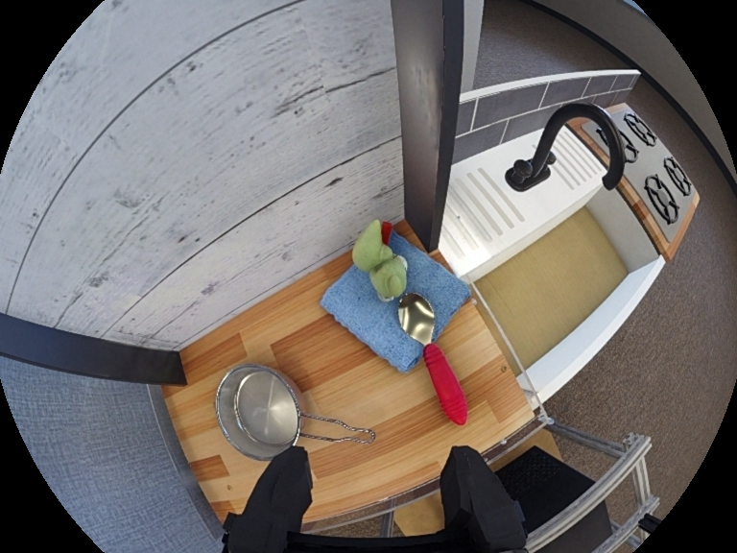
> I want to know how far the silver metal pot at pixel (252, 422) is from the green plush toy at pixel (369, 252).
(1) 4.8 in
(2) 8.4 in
2
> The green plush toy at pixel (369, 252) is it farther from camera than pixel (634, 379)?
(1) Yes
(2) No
2
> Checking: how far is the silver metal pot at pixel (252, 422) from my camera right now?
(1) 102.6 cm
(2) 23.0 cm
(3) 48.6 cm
2
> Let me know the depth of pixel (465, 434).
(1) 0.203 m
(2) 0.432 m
1
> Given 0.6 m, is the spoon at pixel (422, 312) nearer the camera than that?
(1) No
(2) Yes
2
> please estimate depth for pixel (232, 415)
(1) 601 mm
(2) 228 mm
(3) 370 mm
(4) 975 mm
2
